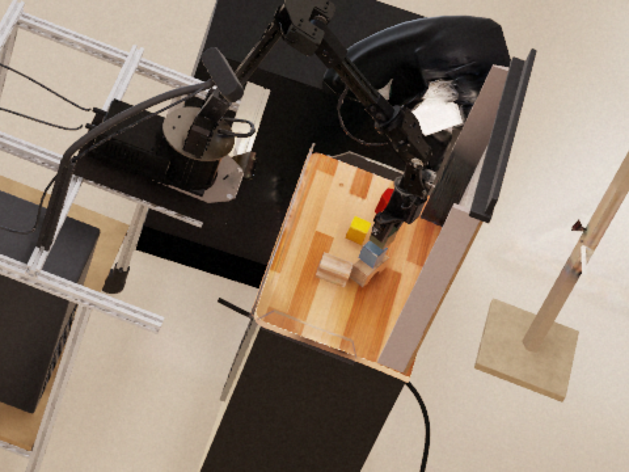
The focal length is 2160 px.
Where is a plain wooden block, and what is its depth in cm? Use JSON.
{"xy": [326, 265], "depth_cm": 333.2}
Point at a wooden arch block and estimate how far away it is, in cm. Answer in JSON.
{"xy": [361, 278], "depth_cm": 335.0}
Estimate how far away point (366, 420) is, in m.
3.350
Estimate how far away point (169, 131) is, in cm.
328.3
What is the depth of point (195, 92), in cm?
299.7
